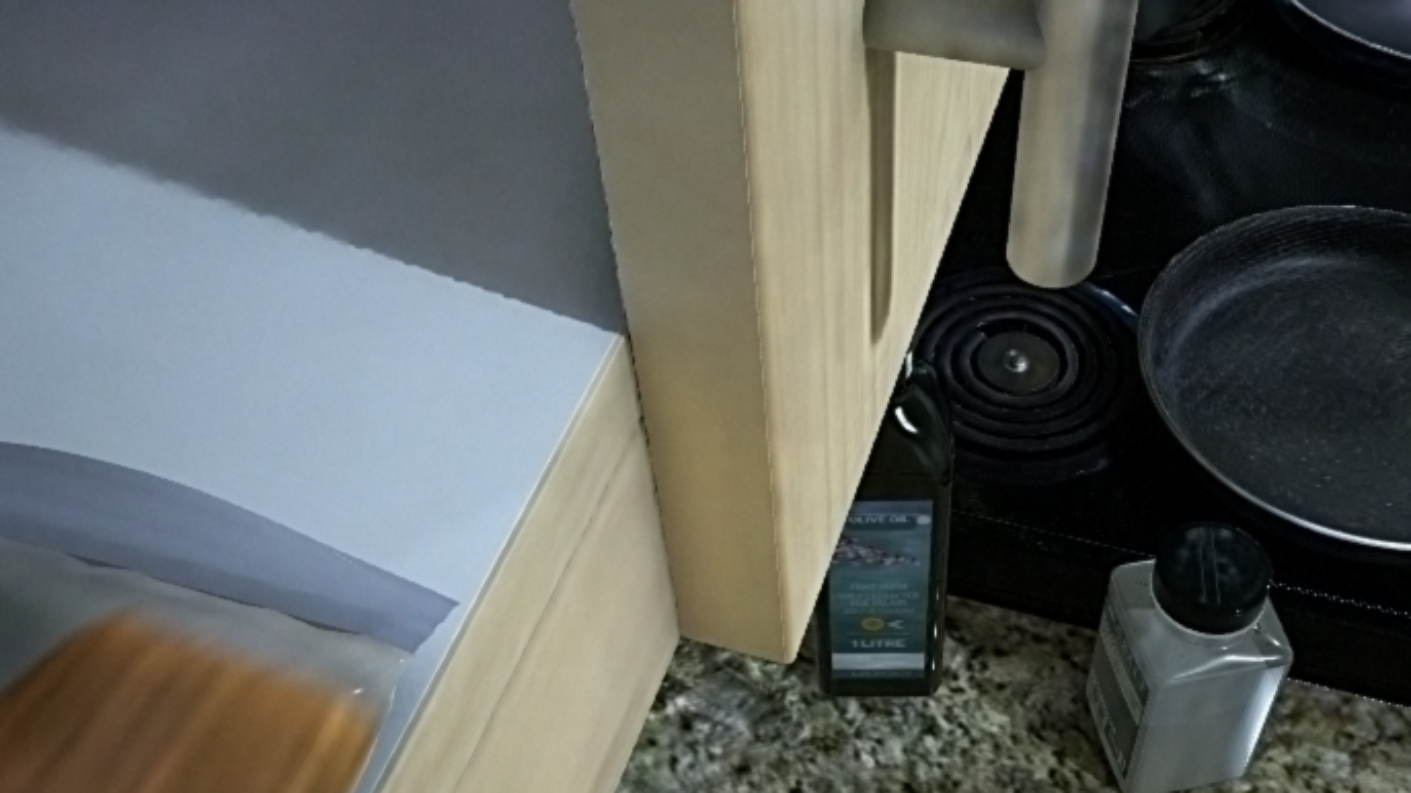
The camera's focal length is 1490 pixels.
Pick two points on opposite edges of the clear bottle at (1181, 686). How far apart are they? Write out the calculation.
Physical size: about 10.3 cm
Edge pixels: (1090, 667), (1273, 706)
Size in pixels = sqrt((1273 - 1090)^2 + (706 - 667)^2) = 187 px
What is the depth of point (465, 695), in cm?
15.3
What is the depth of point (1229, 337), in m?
0.958
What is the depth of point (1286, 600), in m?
0.835
